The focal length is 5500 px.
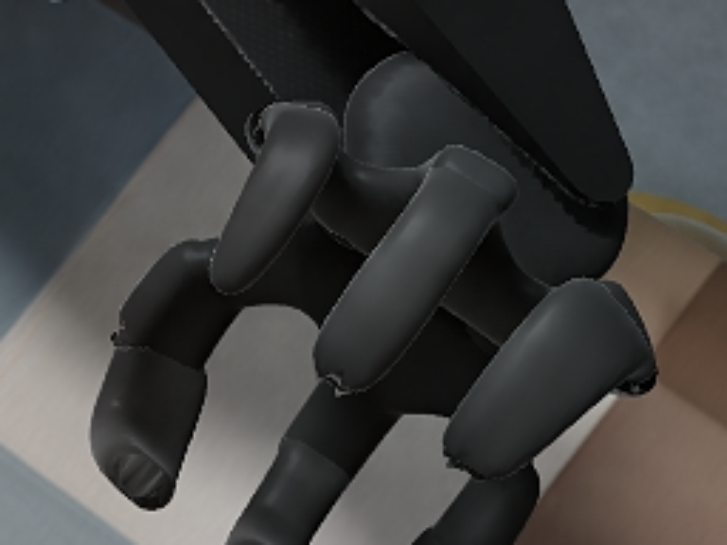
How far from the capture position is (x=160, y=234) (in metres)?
0.692

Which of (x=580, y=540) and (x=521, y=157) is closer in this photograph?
(x=521, y=157)

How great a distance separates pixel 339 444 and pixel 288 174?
60 mm

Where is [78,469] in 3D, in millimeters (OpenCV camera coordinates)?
(-35, 24, 670)

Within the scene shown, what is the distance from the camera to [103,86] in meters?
0.701

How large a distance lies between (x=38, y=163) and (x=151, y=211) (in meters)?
0.016

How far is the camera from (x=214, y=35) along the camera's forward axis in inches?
23.32

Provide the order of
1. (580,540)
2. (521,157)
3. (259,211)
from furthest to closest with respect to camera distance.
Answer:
1. (580,540)
2. (521,157)
3. (259,211)

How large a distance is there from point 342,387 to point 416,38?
0.048 meters

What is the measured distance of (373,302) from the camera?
529 millimetres

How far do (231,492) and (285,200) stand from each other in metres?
0.149

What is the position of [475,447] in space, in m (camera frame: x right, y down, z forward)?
(0.011, 0.017, 0.533)

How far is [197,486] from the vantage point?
26.52 inches

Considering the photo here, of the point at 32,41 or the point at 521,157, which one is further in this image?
the point at 32,41

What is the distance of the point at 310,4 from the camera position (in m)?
0.595

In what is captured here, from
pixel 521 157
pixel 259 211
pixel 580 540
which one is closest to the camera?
pixel 259 211

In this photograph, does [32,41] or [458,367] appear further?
[32,41]

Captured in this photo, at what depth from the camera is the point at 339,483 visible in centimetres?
58.3

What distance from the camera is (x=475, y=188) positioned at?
0.535 metres

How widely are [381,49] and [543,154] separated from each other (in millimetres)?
38

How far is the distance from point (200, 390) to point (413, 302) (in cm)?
5.7

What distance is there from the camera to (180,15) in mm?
596

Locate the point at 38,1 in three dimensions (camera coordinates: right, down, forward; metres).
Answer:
(-0.042, -0.035, 0.705)
